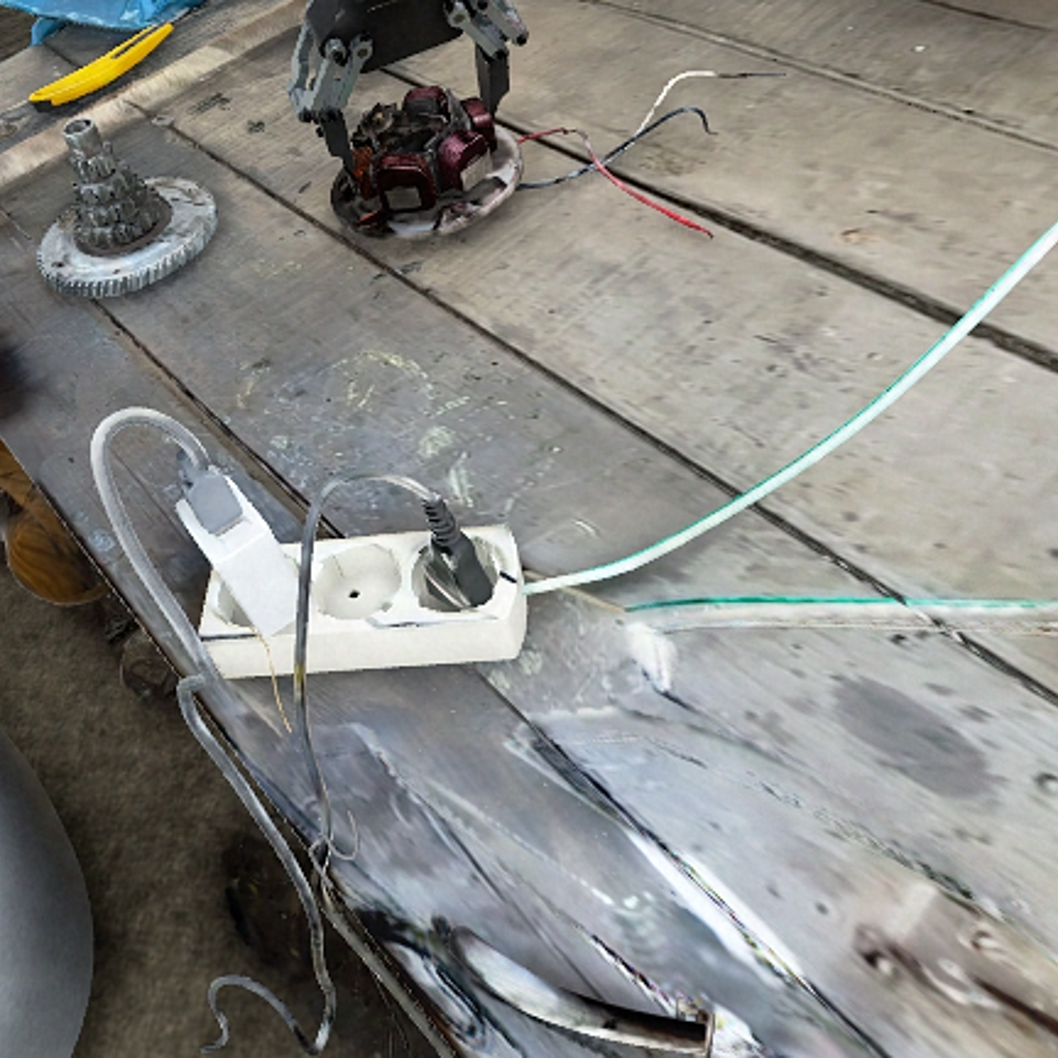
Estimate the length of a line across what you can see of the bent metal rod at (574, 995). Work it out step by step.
True span ≈ 8.3 cm
Endpoints: (450, 954), (712, 1041)
Span in the image = √((712 − 450)² + (1041 − 954)²) = 276 px
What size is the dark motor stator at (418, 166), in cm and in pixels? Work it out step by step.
True span ≈ 11.8 cm
Endpoints: (331, 204), (505, 129)
Span in the image = √((505 − 331)² + (204 − 129)²) = 189 px
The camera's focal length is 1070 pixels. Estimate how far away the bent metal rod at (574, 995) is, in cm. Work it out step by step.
Distance from the camera = focal length × true span / span in the image = 1070 × 8.3 / 276 = 32.2 cm
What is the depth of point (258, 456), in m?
0.549
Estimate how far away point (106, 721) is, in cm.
118.3
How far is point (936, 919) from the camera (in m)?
0.338
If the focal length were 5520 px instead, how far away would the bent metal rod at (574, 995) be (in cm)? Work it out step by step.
Distance from the camera = focal length × true span / span in the image = 5520 × 8.3 / 276 = 166.0 cm
